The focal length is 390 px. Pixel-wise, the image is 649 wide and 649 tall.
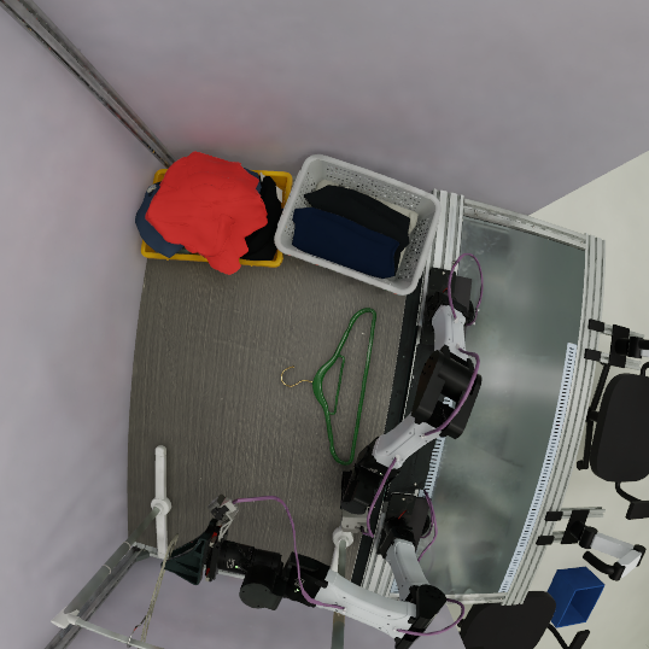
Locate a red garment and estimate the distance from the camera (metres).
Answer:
(199, 212), 0.821 metres

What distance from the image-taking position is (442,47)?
444mm

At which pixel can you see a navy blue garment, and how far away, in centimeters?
(376, 252), 91.4 centimeters

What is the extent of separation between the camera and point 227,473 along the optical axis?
3.195 ft

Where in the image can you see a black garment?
(379,222)

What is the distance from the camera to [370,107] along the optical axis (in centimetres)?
65.2

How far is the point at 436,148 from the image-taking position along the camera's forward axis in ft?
2.52

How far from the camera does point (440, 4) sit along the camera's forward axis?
357 mm

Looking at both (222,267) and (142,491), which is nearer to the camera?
(222,267)

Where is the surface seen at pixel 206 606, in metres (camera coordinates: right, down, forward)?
(-0.328, 0.796, 0.851)

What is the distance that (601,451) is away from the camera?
126.1 cm

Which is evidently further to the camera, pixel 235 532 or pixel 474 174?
pixel 235 532

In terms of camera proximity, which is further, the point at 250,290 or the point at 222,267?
the point at 250,290

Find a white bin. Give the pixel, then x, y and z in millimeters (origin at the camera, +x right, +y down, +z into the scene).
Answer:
(408, 279), at (200, -109, 906)

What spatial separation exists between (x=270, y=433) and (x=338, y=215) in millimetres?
583

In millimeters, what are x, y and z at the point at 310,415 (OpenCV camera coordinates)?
(-35, 235, 978)

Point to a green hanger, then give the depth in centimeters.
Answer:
(325, 366), 97.3 centimeters

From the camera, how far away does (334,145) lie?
2.739ft

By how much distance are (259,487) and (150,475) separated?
0.33 m

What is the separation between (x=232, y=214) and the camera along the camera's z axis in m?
0.84

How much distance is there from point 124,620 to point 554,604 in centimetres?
180.0

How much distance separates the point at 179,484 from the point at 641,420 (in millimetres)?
1841
